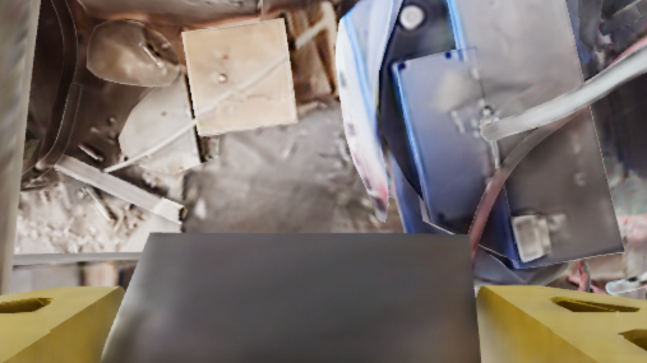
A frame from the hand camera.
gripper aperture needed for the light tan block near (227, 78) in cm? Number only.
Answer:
11
